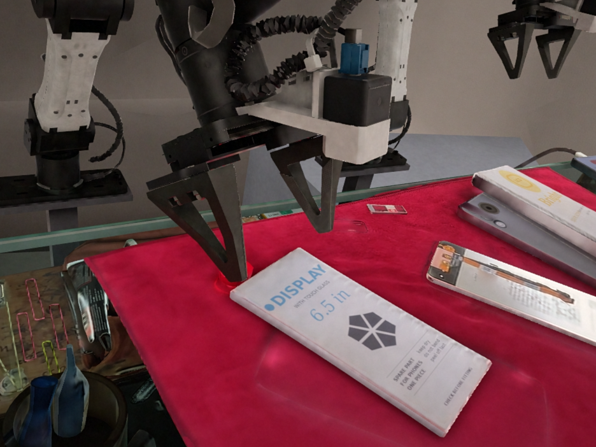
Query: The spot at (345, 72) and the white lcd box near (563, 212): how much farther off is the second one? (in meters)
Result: 0.270
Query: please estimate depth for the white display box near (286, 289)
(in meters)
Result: 0.390
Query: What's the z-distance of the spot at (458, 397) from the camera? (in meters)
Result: 0.332
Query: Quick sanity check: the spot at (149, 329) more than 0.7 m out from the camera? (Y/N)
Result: N.
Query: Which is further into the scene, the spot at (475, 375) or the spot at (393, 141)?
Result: spot at (393, 141)
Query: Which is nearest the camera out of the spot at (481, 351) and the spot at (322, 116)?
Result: spot at (322, 116)
